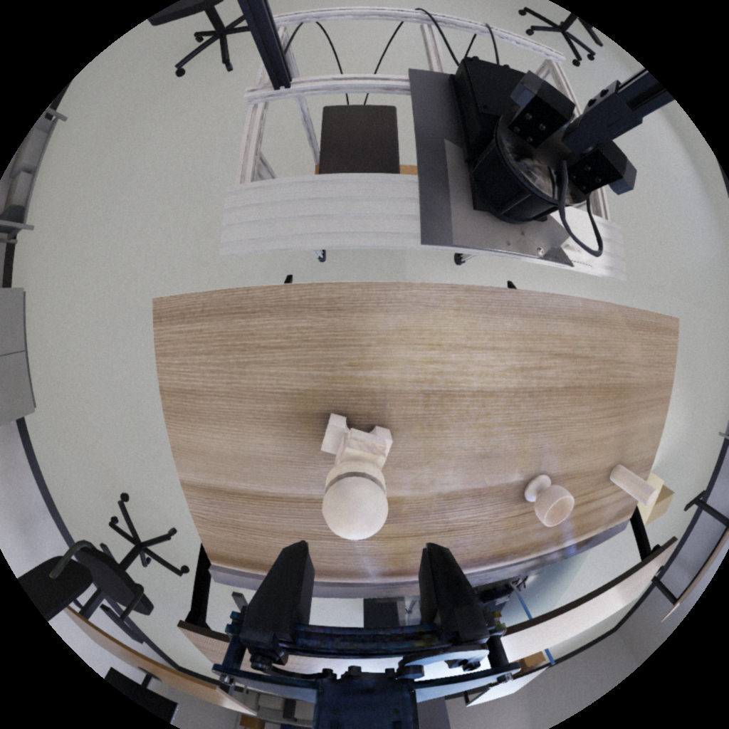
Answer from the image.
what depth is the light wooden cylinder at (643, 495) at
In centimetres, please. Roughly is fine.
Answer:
23
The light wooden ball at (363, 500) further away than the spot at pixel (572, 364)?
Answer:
No.
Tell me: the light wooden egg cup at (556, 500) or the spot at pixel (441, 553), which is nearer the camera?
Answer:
spot at pixel (441, 553)
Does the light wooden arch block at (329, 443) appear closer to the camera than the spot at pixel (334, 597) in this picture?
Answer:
Yes.
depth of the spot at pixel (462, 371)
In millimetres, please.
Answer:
273
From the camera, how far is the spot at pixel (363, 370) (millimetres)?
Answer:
272
